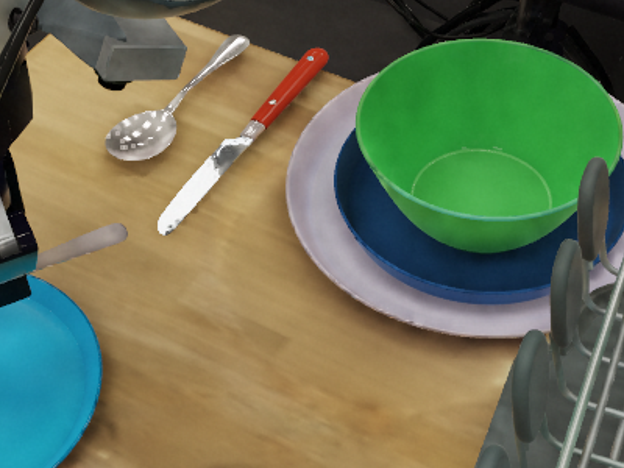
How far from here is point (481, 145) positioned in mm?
874

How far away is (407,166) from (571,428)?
0.965 ft

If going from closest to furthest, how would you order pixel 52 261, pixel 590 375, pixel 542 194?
pixel 590 375 < pixel 52 261 < pixel 542 194

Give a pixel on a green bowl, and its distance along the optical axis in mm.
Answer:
(528, 131), 862 mm

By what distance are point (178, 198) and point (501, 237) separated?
0.22 metres

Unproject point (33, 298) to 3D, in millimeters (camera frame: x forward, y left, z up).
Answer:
(804, 167, -39)

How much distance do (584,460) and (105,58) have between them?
0.29 m

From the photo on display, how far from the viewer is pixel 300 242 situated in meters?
0.81

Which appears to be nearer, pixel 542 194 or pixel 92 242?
pixel 92 242

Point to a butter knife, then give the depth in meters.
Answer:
(290, 91), 0.921 meters

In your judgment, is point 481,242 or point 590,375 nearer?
point 590,375

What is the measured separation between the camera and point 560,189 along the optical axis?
0.84 meters

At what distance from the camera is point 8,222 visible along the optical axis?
63.6cm

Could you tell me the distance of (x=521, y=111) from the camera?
86.1 cm

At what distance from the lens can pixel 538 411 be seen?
2.051 feet

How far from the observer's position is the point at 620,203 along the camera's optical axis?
836 millimetres

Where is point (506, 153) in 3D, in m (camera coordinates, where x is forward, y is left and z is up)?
(0.871, -0.127, 0.052)

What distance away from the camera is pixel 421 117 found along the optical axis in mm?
859

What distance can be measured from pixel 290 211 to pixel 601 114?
0.20 m
